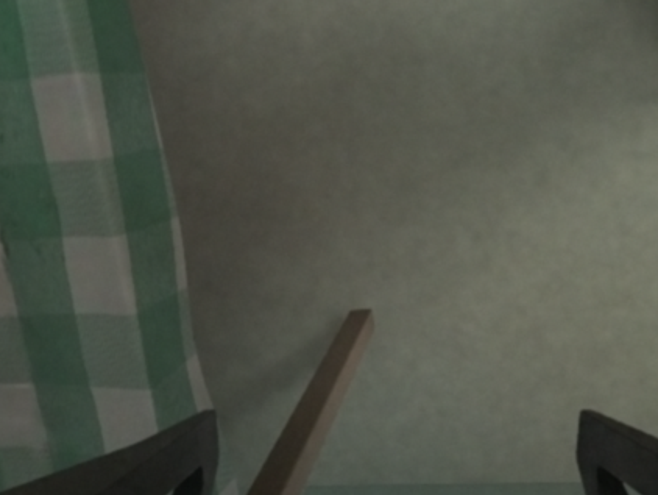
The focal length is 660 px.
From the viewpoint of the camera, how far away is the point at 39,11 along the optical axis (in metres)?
0.281

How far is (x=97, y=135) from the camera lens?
0.295m

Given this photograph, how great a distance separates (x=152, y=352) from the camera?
0.325 meters

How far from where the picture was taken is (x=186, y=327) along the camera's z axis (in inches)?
13.98

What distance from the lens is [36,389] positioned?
0.340m

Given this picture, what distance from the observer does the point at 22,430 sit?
0.350 m

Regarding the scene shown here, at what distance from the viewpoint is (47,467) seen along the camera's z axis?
353 millimetres
